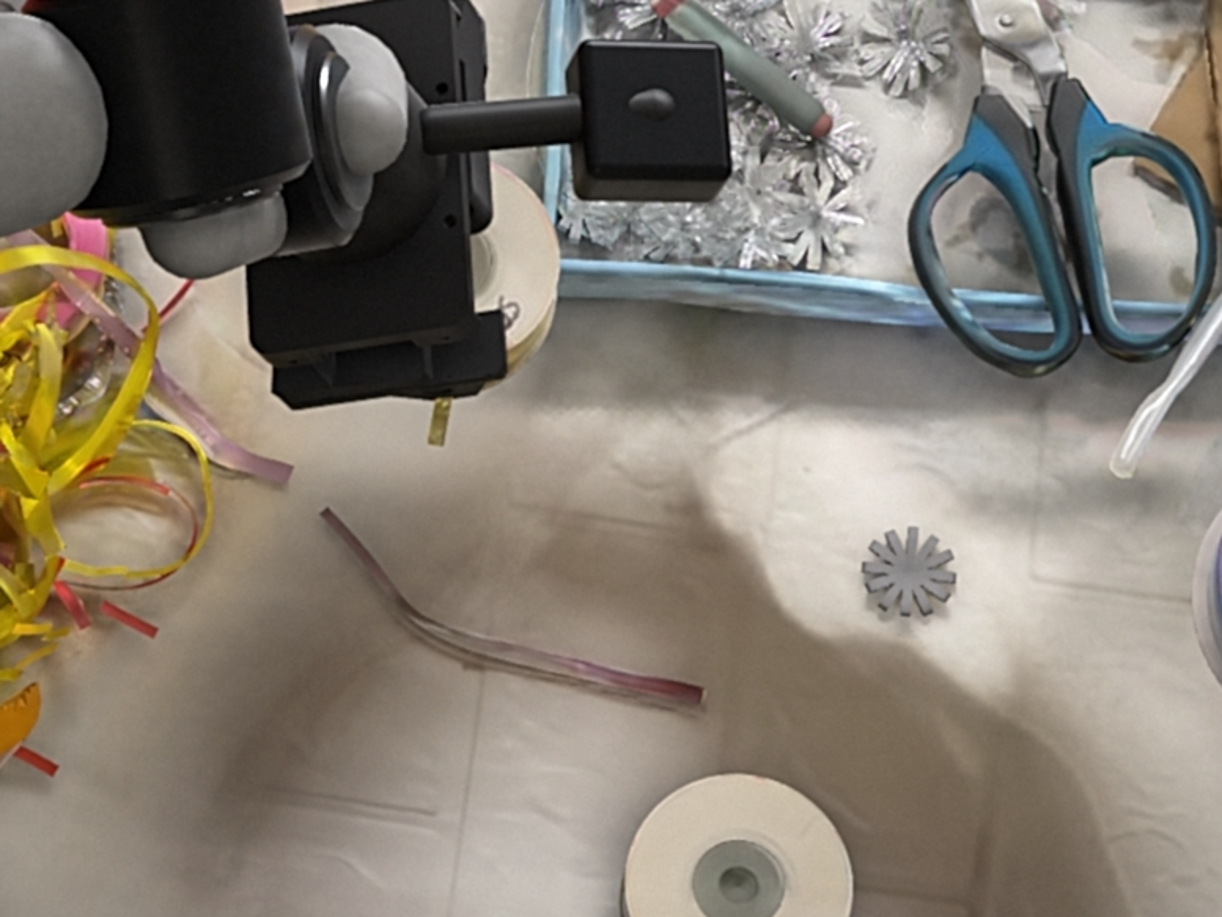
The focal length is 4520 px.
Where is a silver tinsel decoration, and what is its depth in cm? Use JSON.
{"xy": [908, 66], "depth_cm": 146.6}
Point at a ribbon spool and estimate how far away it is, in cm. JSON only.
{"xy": [733, 894], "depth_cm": 136.7}
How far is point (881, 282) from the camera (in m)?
1.451
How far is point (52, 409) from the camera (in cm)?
138.0
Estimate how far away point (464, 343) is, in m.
1.287
